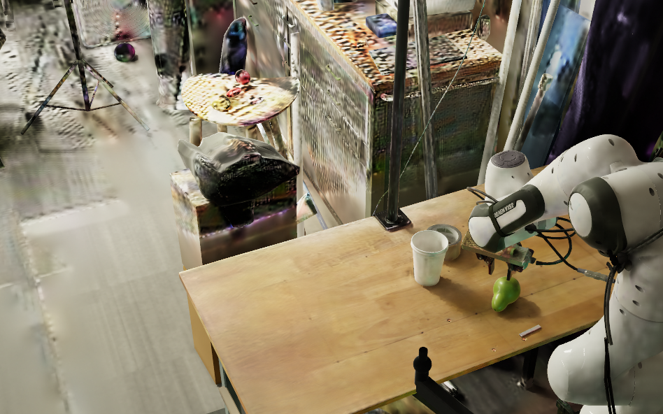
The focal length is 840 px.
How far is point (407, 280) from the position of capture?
2080 millimetres

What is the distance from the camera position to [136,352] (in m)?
3.078

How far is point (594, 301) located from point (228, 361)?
0.881 m

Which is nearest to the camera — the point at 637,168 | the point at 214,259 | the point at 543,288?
the point at 637,168

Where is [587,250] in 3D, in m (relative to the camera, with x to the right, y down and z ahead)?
(0.664, 0.113, 2.168)

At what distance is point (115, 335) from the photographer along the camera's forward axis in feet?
10.347

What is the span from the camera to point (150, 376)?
298.1 centimetres

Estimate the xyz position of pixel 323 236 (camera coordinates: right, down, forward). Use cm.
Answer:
(-2.1, 7.9, 223.0)

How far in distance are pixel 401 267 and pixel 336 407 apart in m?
0.484

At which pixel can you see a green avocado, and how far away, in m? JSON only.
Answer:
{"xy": [505, 290], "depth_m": 1.970}

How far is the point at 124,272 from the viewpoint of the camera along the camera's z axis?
3.454 meters

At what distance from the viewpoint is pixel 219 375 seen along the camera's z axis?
9.616 ft

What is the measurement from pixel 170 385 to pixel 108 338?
0.361 metres

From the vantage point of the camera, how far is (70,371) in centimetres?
300.6

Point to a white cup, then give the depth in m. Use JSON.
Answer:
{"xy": [433, 257], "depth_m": 1.994}

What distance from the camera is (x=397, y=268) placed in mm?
2118

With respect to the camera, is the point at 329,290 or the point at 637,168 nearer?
the point at 637,168

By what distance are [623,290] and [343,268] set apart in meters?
0.937

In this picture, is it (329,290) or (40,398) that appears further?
(40,398)
